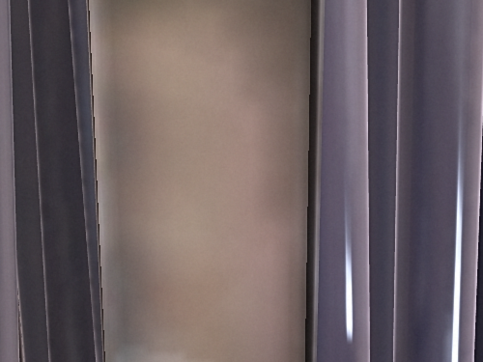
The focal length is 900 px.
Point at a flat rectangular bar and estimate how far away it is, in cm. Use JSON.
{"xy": [236, 39], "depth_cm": 9.9}
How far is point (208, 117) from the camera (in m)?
0.10
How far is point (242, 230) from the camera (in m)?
0.10
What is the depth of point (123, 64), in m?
0.10
